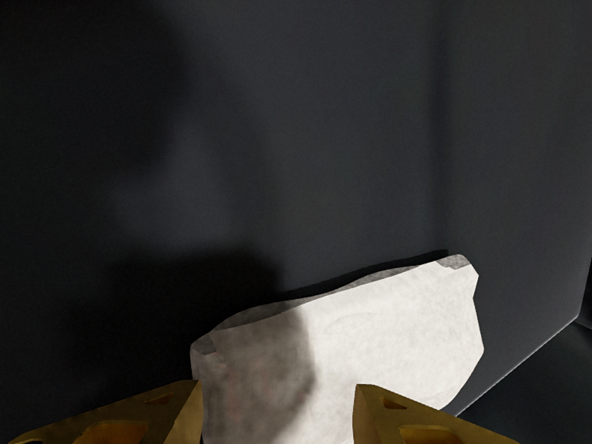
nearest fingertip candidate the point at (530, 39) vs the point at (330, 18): The point at (330, 18).
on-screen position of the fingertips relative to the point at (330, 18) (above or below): Below.
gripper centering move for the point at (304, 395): 1 cm right and 2 cm down.
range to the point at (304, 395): 12 cm.
